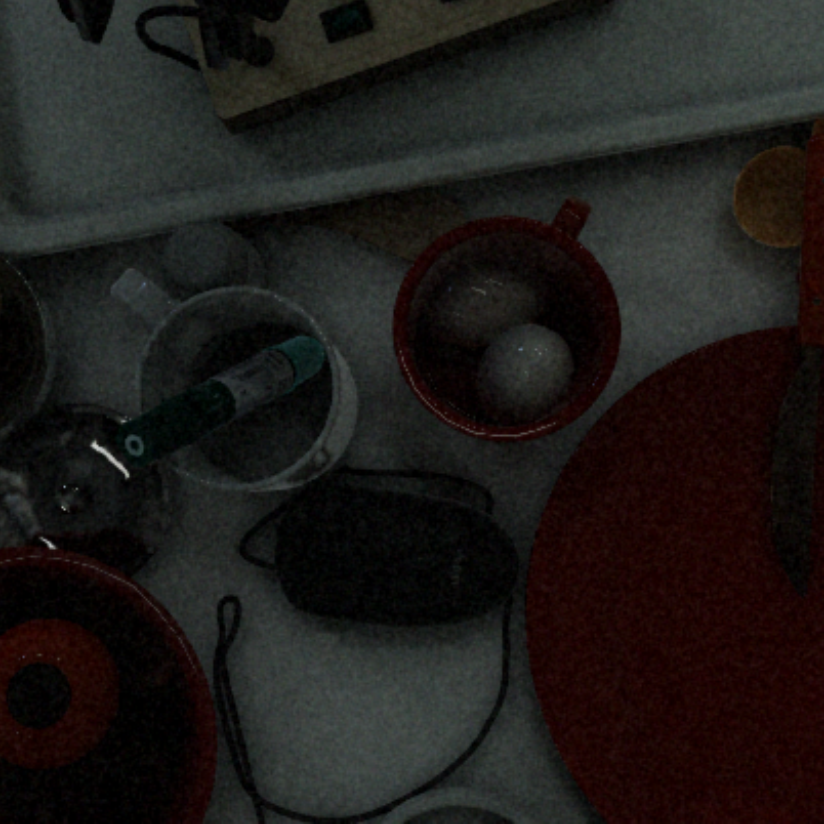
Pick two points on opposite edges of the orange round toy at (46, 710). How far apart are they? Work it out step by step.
Physical size: about 6.2 cm
Opposite edges: (46, 619), (46, 768)
Size in the image = 768 - 619 = 149 px
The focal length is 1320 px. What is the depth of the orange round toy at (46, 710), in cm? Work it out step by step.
Depth = focal length * physical size / size in the image = 1320 * 6.2 / 149 = 54.9 cm
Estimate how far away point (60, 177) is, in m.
0.629
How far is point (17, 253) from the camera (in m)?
0.597
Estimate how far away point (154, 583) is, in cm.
61.1
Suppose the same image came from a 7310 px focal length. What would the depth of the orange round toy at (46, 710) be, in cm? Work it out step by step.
Depth = focal length * physical size / size in the image = 7310 * 6.2 / 149 = 304.2 cm
